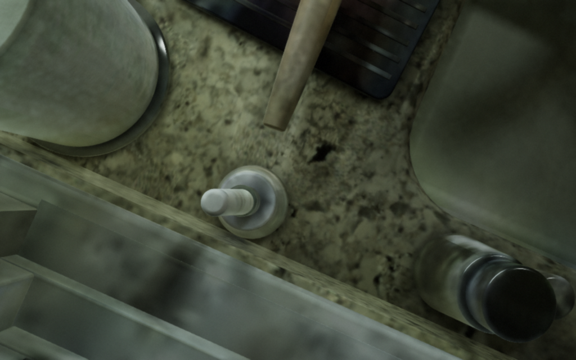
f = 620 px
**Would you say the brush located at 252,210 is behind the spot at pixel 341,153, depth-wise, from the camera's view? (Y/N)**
N

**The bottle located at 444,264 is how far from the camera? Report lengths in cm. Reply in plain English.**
Seen from the camera, the bottle located at 444,264 lies at a depth of 52.1 centimetres.

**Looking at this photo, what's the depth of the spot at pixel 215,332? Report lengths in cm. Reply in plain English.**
Seen from the camera, the spot at pixel 215,332 lies at a depth of 41.8 centimetres.

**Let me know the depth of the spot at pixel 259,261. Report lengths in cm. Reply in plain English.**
The depth of the spot at pixel 259,261 is 51.2 centimetres.

